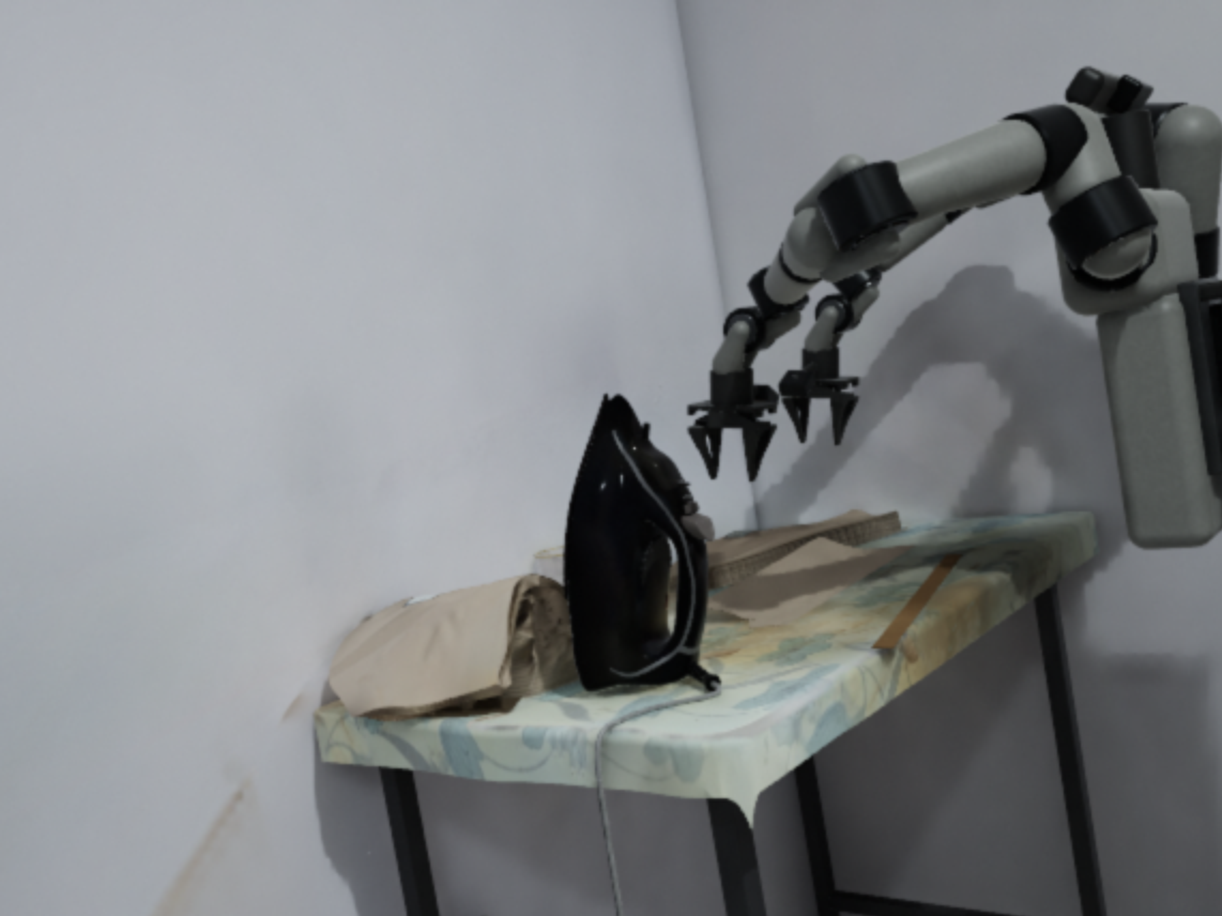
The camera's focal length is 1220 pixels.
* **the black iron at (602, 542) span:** 29 cm.
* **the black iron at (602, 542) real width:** 16 cm.
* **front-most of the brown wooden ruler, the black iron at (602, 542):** The black iron.
